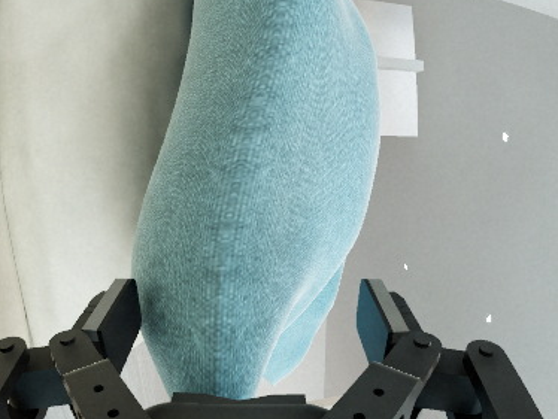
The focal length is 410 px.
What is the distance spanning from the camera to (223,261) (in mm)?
121

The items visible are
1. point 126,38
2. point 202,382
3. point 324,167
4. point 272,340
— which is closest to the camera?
point 202,382

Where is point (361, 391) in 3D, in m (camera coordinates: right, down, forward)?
(0.018, 0.038, 0.080)

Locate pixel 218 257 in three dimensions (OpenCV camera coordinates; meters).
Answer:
(-0.018, 0.014, 0.123)

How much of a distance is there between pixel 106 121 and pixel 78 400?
8.22 inches

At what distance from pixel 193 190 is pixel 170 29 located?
19.7 cm

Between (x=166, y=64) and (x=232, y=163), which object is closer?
(x=232, y=163)

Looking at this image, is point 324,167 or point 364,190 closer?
point 324,167

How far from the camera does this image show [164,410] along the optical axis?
0.261 ft

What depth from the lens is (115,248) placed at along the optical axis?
25.8 cm

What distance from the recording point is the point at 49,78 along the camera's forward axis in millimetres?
219

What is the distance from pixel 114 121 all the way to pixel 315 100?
5.62 inches

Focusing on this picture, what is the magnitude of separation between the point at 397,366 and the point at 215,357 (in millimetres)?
49

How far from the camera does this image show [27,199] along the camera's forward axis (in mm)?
225

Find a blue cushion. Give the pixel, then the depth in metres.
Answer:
(240,111), 0.154 metres

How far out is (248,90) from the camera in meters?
0.158

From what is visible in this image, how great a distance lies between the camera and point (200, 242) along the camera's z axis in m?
0.129

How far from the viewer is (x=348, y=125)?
0.667 feet
